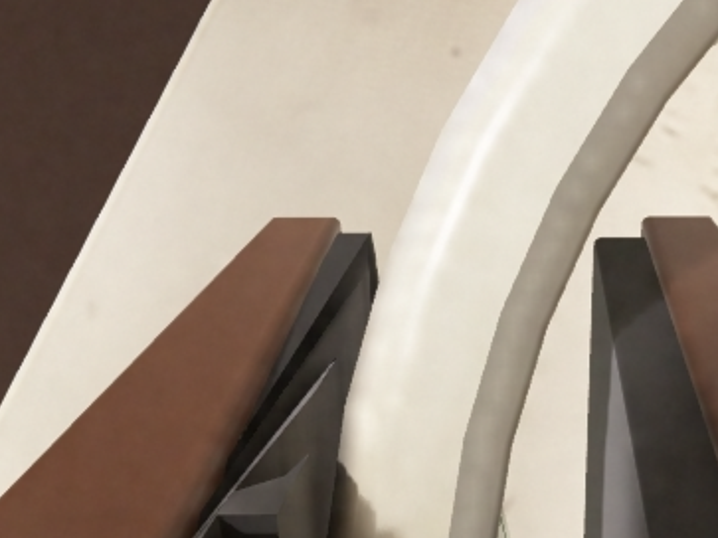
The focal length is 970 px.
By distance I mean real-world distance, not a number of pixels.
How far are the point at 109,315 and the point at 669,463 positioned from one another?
0.246 meters

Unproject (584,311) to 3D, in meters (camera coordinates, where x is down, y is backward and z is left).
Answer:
(0.011, -0.244, -0.058)

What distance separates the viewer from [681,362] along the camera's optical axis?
0.135ft

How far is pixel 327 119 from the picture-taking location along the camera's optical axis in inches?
10.03

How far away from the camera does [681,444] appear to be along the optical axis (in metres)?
0.035

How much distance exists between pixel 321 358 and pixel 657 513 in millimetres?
18

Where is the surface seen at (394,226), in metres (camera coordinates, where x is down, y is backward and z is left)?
(-0.011, -0.253, -0.009)

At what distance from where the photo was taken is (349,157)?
10.00 inches

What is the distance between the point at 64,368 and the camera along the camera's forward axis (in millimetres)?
271

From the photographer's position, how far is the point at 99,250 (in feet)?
0.877

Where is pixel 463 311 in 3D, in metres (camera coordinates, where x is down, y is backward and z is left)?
(0.002, -0.038, -0.004)

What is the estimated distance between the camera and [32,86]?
3.363ft

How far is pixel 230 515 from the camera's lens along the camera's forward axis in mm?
33

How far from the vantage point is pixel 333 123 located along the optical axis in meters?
0.255
